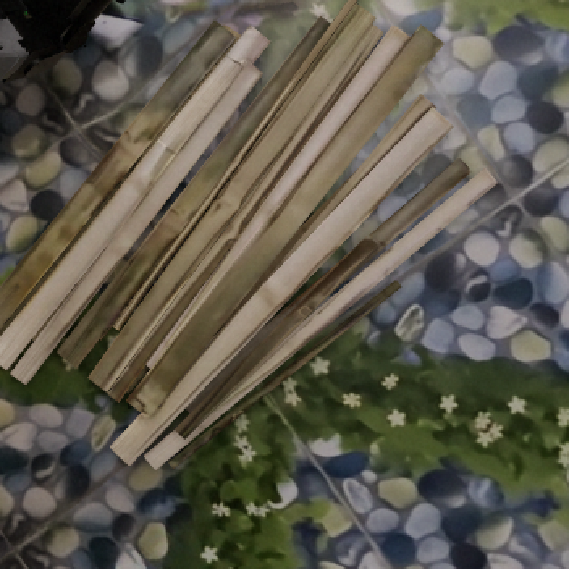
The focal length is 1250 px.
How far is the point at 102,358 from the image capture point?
67.86 inches

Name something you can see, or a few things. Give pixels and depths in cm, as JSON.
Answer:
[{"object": "long wooden strip", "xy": [225, 199], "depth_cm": 171.8}]

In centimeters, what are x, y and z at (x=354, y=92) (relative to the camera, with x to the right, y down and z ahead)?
(9.4, -25.8, 171.4)

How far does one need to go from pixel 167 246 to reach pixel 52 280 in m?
0.17

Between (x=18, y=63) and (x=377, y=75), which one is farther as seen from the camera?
(x=377, y=75)

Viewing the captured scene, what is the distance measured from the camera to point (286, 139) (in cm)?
171.8

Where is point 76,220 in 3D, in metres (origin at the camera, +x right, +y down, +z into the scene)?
(-0.288, -0.089, 1.722)

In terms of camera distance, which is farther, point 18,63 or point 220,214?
point 220,214

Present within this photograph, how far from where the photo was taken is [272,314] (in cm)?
172.3

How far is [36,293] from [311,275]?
38.3cm

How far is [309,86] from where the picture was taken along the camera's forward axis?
1.72 metres

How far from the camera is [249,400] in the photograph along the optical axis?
5.715 feet

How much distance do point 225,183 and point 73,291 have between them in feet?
0.85

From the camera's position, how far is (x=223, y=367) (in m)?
1.74

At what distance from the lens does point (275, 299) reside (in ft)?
5.64

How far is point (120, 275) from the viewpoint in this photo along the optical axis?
1730 millimetres

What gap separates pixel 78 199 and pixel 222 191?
0.20m
